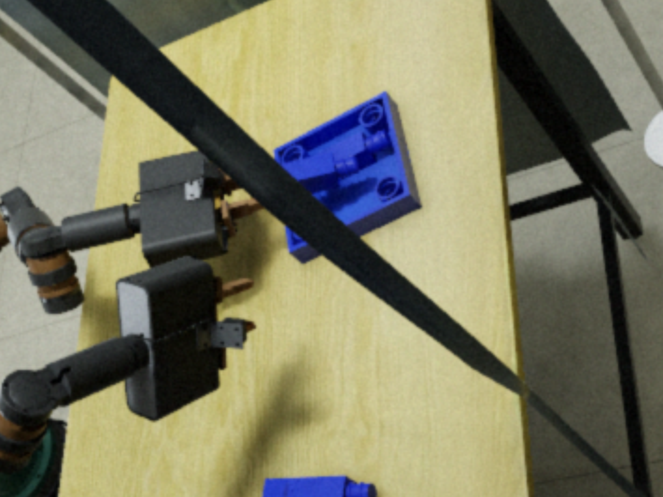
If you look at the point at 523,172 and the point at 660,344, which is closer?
the point at 660,344

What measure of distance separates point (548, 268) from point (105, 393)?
3.064 feet

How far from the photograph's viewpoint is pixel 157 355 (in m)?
1.12

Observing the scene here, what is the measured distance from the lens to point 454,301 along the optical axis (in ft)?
4.09

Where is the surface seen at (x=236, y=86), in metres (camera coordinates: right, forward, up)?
(-0.129, 1.597, 0.219)

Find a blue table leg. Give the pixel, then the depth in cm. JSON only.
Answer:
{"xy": [327, 492], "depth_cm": 118.2}

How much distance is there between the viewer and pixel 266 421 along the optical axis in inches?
51.29

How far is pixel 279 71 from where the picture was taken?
61.60 inches

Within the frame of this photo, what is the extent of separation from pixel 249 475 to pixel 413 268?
0.29m

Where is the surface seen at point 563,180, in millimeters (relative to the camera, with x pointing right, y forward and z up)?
(422, 2166, 124)

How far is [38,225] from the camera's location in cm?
149.9

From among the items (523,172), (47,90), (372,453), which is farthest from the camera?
(47,90)

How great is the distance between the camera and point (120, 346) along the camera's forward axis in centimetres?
109.8

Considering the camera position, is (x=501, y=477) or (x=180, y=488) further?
(x=180, y=488)

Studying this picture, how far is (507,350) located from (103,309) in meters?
0.59

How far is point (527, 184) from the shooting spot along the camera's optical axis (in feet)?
7.23

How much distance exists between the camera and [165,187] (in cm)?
136.1

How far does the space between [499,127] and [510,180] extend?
905mm
